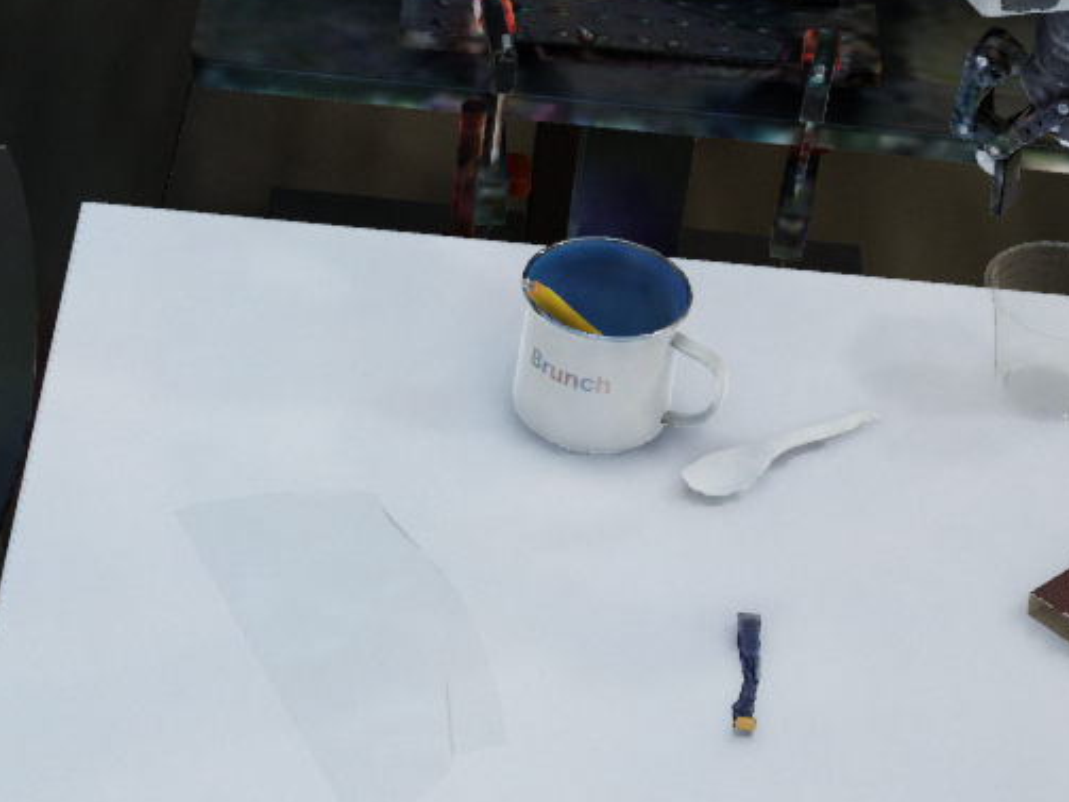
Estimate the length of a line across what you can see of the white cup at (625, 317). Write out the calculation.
Physical size ≈ 12.2 cm
Endpoints: (615, 450), (631, 243)
Size in the image = √((631 - 615)² + (450 - 243)²) = 208 px
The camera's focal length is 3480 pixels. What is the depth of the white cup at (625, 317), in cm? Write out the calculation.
Distance = focal length · physical size / size in the image = 3480 · 12.2 / 208 = 204.1 cm
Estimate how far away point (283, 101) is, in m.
3.569
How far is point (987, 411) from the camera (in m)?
2.050
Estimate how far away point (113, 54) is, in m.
3.629
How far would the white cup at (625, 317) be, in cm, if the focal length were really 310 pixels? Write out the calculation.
Distance = focal length · physical size / size in the image = 310 · 12.2 / 208 = 18.2 cm
